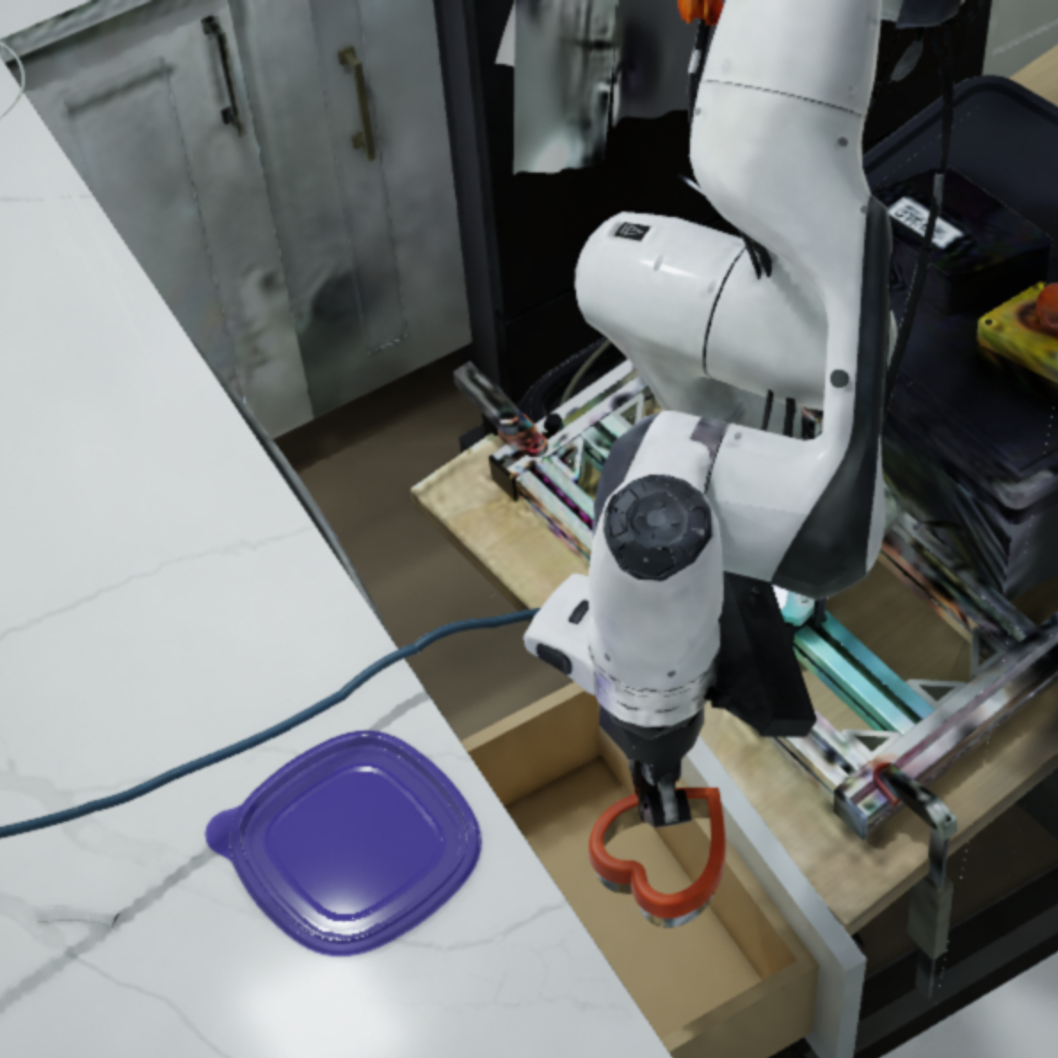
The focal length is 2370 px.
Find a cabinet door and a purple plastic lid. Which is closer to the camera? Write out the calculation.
Cabinet door: pixel (349, 274), depth ≈ 291.1 cm
Purple plastic lid: pixel (377, 815), depth ≈ 181.2 cm
Compare the depths: 181.2 < 291.1
Answer: purple plastic lid
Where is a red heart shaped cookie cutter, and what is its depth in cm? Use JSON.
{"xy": [685, 905], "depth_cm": 169.5}
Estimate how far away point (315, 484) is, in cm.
316.5
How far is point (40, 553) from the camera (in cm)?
197.6
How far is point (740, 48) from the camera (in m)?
1.50
